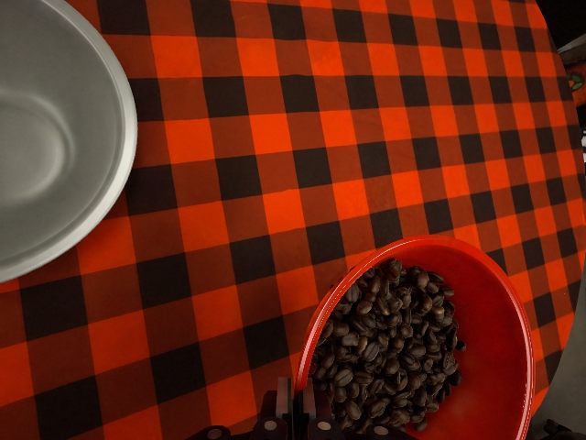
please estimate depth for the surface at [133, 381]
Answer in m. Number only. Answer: 0.257
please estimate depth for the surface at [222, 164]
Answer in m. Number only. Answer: 0.301
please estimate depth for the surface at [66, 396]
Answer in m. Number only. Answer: 0.241
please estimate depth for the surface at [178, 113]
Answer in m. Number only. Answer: 0.291
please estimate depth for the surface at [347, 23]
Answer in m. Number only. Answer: 0.371
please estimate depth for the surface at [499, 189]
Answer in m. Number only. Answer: 0.436
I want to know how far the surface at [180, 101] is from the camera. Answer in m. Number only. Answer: 0.293
